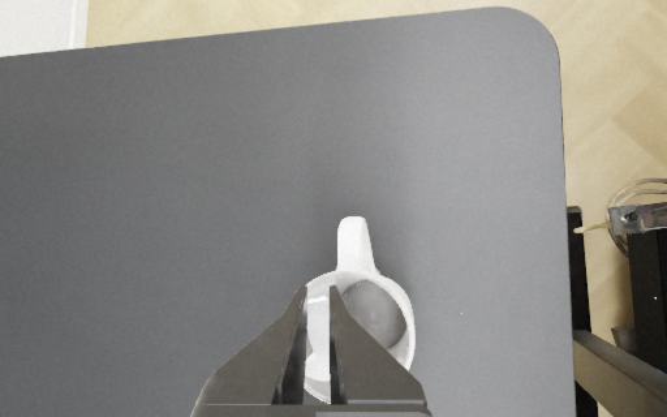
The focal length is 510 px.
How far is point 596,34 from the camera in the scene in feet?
3.736

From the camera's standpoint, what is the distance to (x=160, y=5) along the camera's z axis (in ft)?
4.509

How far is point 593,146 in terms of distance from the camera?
1.121 m

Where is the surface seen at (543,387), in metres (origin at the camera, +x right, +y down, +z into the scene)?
(0.170, 0.145, 0.413)

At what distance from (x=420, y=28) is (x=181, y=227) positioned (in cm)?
28.9

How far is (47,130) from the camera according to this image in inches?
20.91

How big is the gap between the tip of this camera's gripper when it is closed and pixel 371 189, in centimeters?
25.9

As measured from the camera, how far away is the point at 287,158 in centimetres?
47.4

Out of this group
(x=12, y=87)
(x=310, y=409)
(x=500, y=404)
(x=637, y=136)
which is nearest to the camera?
(x=310, y=409)

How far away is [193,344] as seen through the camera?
18.85 inches

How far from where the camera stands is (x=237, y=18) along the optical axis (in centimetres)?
132.4

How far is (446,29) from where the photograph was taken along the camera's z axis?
45.4cm

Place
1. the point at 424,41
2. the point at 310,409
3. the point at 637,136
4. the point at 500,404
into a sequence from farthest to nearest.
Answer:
1. the point at 637,136
2. the point at 424,41
3. the point at 500,404
4. the point at 310,409

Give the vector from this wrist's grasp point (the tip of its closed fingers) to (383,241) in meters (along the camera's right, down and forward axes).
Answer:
(0.050, -0.007, 0.245)

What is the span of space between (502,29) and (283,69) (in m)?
0.199

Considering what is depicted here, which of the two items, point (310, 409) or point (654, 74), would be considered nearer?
point (310, 409)

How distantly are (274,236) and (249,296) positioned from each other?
0.060 meters

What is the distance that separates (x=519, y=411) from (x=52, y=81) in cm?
54.9

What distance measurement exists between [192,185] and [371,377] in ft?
1.276

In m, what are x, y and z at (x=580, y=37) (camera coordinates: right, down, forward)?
(0.554, -0.384, 1.145)

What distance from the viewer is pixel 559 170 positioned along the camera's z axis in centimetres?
42.4

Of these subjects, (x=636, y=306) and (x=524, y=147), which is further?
(x=636, y=306)

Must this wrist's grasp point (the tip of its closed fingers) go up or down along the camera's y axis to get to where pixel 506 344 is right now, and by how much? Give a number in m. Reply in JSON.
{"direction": "down", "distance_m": 0.076}

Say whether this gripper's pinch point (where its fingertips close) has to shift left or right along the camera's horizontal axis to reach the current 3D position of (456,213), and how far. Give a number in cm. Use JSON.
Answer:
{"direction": "right", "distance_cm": 11.1}

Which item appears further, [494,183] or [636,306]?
[636,306]

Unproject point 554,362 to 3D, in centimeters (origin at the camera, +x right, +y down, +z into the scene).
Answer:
(17.9, 12.5, 41.3)

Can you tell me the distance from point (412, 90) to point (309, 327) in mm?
293
